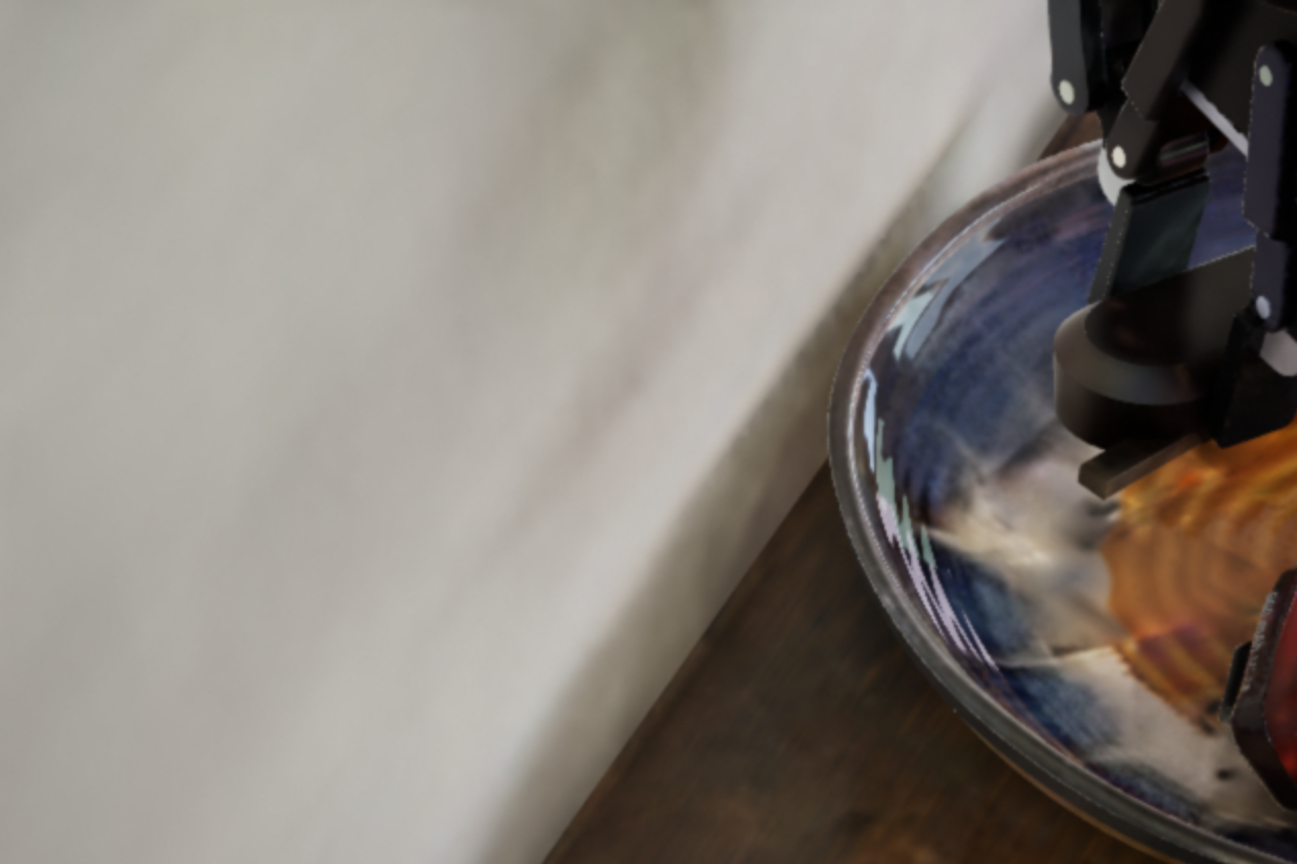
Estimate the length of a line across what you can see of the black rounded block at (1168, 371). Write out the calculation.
True span ≈ 3.9 cm
Endpoints: (1138, 286), (1195, 447)
Span in pixels = √((1195 - 1138)² + (447 - 286)²) = 171 px
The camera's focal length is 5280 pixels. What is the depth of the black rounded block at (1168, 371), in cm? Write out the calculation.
Depth = focal length × true span / span in pixels = 5280 × 3.9 / 171 = 120.4 cm
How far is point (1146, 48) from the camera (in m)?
1.11
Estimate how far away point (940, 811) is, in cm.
121.9
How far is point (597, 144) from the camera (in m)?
1.10
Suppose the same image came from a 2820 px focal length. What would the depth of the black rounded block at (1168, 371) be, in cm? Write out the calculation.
Depth = focal length × true span / span in pixels = 2820 × 3.9 / 171 = 64.3 cm
